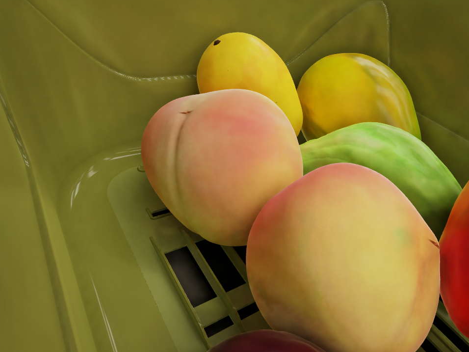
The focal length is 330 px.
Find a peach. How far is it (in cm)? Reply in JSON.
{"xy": [367, 239], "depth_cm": 10.3}
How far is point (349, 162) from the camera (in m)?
0.186
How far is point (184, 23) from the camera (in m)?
0.216
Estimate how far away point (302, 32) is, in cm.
27.1
